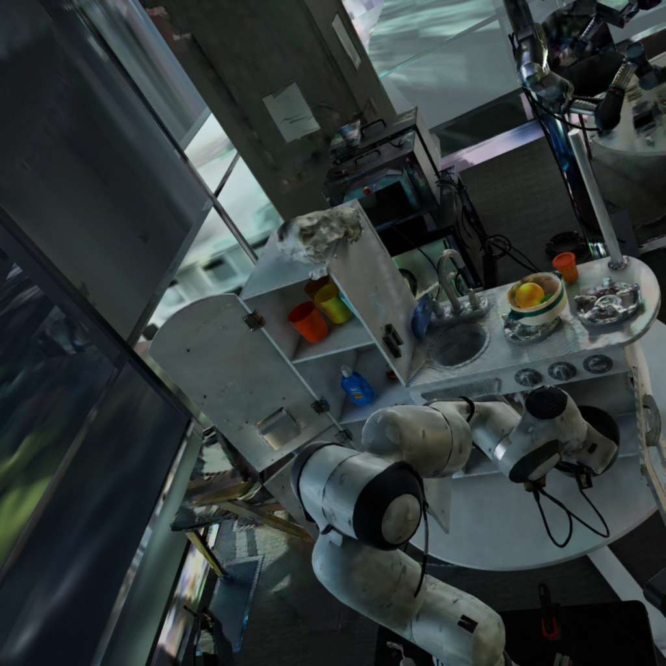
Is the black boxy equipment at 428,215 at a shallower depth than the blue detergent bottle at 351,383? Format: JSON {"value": false}
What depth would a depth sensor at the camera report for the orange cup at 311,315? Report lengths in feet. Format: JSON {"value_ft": 5.1}
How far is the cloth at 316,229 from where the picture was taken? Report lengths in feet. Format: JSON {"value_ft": 4.7}
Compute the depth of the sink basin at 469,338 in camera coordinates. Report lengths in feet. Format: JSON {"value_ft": 5.3}
